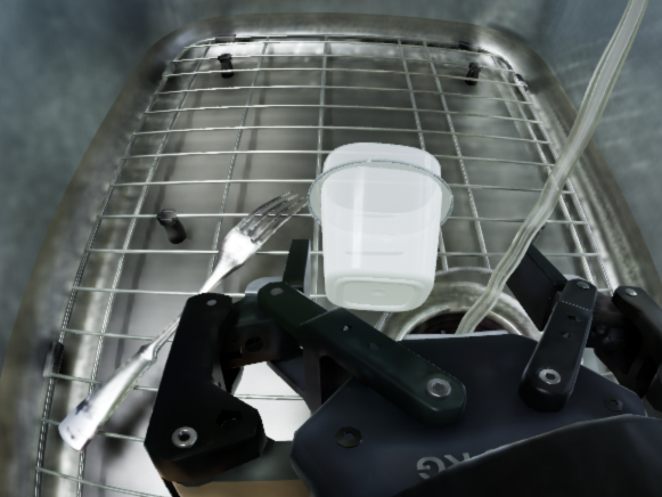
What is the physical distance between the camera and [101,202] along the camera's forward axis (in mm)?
257

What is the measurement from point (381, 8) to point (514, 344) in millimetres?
373

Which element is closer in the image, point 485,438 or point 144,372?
point 485,438

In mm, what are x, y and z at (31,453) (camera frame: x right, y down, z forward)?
(-168, 112, 160)

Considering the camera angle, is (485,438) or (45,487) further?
(45,487)

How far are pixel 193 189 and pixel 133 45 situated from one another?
6.26 inches

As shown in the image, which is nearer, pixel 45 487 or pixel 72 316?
pixel 45 487

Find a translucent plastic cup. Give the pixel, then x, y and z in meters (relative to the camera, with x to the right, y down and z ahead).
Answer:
(377, 249), at (0.019, 0.000, 0.166)

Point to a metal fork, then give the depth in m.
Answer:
(117,384), 0.173 m

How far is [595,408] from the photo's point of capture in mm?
72

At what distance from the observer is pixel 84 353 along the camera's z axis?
0.676 feet

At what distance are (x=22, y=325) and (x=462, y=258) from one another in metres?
0.278

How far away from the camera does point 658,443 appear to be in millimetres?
35

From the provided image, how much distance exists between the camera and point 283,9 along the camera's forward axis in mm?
358

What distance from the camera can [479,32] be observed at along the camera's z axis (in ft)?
1.197

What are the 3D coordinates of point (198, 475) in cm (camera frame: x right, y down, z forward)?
(-2.6, 4.3, 6.6)

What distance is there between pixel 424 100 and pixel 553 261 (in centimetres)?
18.3

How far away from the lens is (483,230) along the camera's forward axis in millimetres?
268

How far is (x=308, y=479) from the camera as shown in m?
0.065

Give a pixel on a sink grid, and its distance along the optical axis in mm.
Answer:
(168, 220), 235 mm
